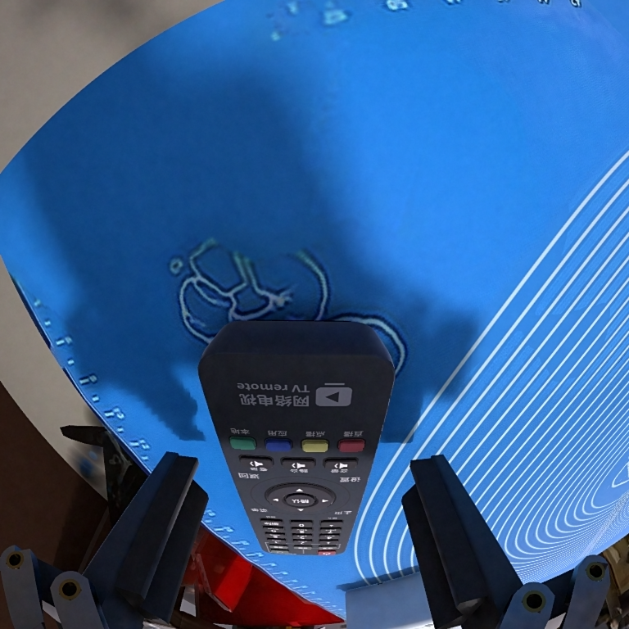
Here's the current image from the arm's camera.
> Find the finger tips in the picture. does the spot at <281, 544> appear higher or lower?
The spot at <281, 544> is lower in the picture.
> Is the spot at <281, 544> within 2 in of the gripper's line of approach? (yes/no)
No
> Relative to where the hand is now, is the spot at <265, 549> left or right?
Left, that's it.
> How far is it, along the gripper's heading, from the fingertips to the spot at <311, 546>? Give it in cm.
About 0.9 cm.
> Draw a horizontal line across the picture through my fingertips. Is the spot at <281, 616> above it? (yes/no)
No.
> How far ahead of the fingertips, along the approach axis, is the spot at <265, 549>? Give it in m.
Roughly 0.013 m.
